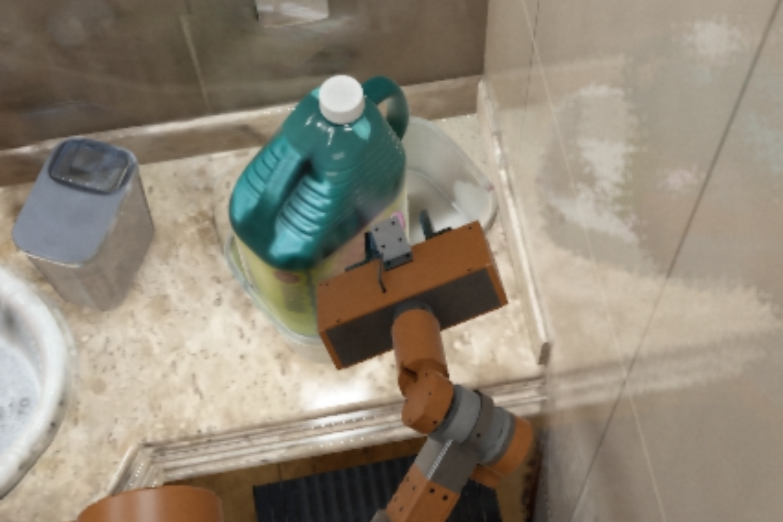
Length of the translucent rounded rectangular cap seen at [103, 167] (longest side) (m)? 0.07
is the translucent rounded rectangular cap seen at [103, 167] over 0.02 m wide yes
For the log: distance between the translucent rounded rectangular cap seen at [103, 167] and the clear container seen at [101, 277] (m)? 0.12
